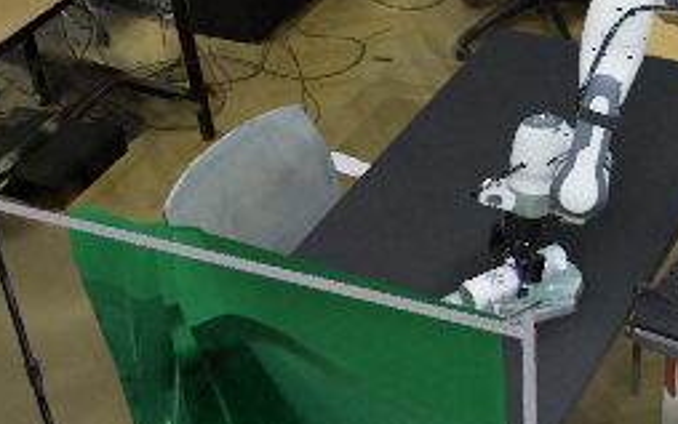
measured depth of pixel 545,164 = 258cm
pixel 532,233 to the aerosol can located at 497,284 straight line = 12cm
lens-to-aerosol can located at 497,284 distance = 271cm
pixel 375,180 or pixel 489,185 in front = pixel 489,185
greater camera distance (pixel 417,174, pixel 620,44) = pixel 417,174
sensor-to-pixel 583,172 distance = 249cm
3D distance between pixel 583,172 and pixel 375,180 = 75cm
pixel 532,233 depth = 266cm
